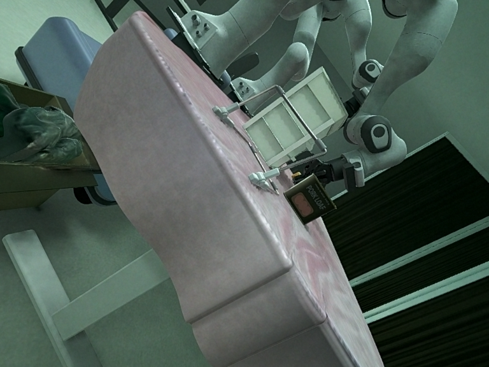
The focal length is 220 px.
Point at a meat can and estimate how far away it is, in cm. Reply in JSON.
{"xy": [307, 192], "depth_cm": 51.5}
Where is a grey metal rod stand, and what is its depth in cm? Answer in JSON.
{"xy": [260, 178], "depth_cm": 32.3}
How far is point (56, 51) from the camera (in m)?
0.801
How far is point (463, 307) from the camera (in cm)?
84.5
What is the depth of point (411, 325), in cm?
90.1
